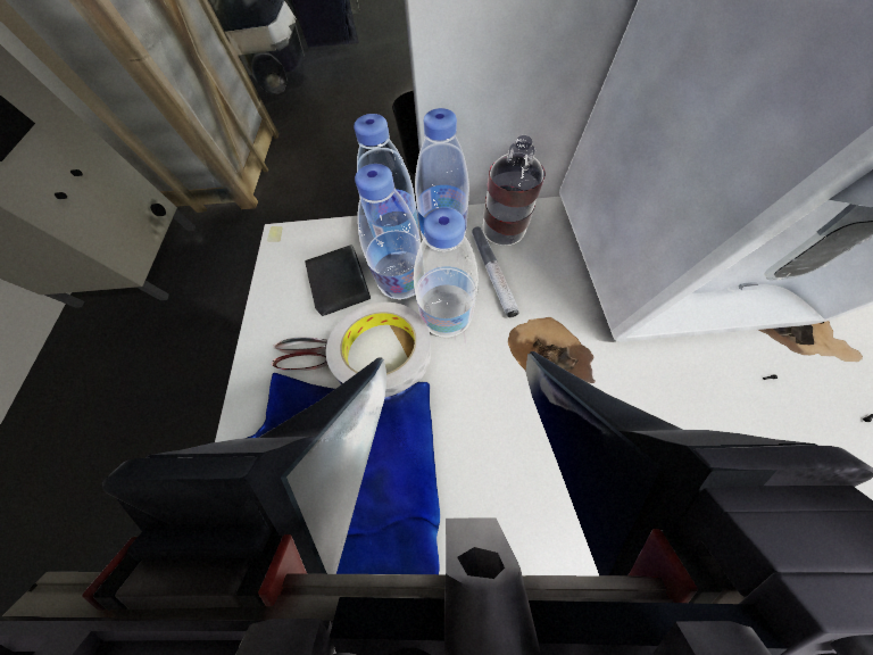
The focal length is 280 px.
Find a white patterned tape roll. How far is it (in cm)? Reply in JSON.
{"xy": [337, 350], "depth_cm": 30.6}
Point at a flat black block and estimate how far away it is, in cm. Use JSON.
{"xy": [329, 279], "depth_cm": 36.6}
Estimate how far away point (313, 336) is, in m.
0.355
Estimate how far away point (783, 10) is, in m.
0.149
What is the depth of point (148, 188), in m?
1.227
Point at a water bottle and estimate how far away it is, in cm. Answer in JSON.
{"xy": [377, 218], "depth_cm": 25.6}
